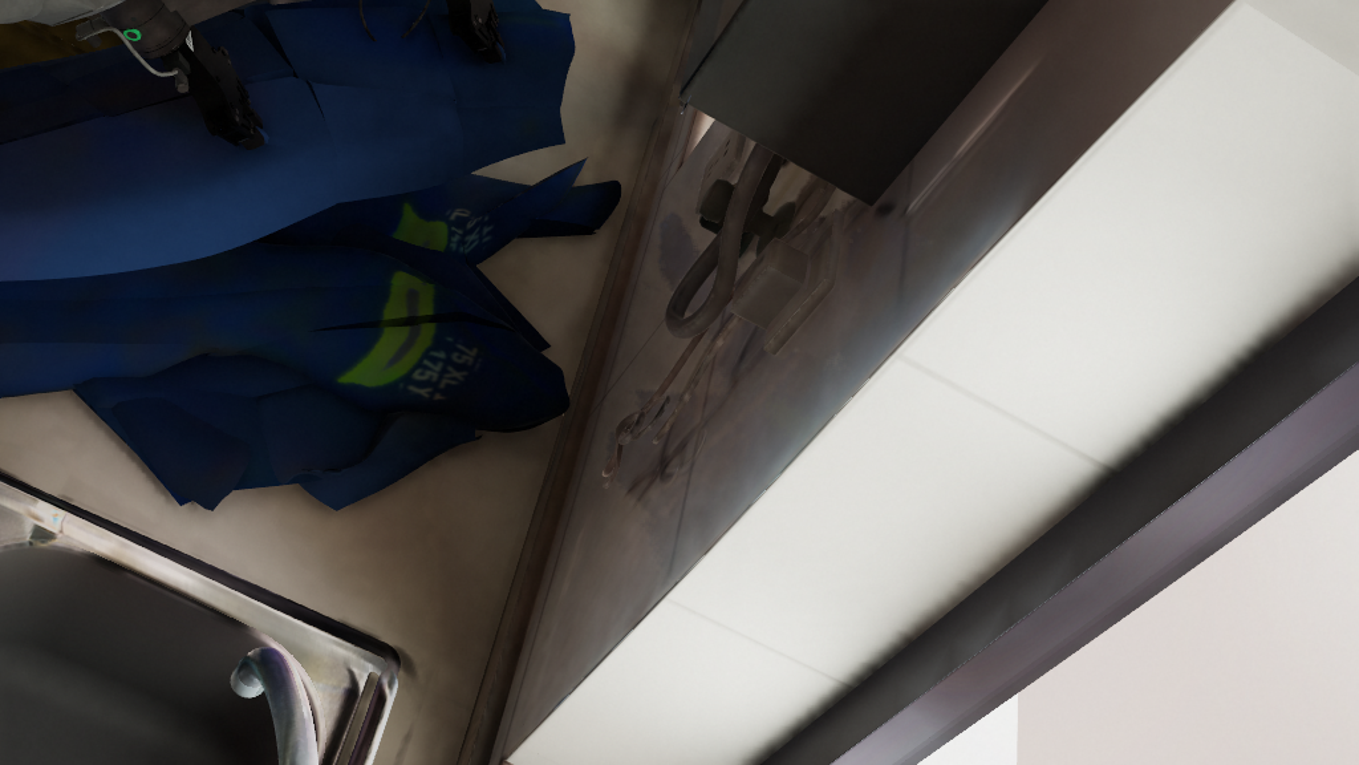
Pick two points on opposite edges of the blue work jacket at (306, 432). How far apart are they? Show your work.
True size ≈ 35.4 cm
Edge pixels: (114, 432), (474, 432)
Size in pixels = 474 - 114 = 360 px
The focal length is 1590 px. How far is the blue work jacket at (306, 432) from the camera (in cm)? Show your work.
Distance from the camera = focal length * true size / size in pixels = 1590 * 35.4 / 360 = 156.3 cm
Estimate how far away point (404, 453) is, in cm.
157.5
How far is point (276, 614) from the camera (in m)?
1.43
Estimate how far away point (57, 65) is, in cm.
155.6
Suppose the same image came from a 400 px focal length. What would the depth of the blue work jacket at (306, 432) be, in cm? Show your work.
Distance from the camera = focal length * true size / size in pixels = 400 * 35.4 / 360 = 39.3 cm
